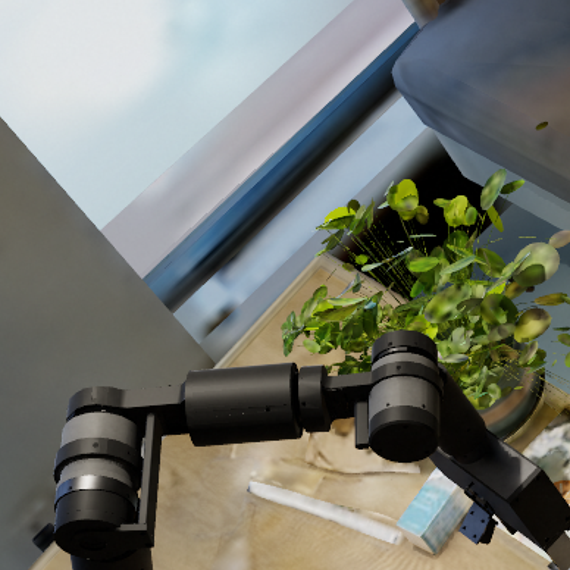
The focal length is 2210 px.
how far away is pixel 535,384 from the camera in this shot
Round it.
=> ~244 centimeters
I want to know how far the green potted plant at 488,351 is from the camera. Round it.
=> ~237 centimeters
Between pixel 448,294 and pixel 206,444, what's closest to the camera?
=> pixel 206,444
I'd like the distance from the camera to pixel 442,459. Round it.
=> ~204 centimeters
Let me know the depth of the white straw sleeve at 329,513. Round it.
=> ~251 centimeters
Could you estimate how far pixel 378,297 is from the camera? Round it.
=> ~235 centimeters
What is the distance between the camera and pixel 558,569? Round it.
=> ~209 centimeters
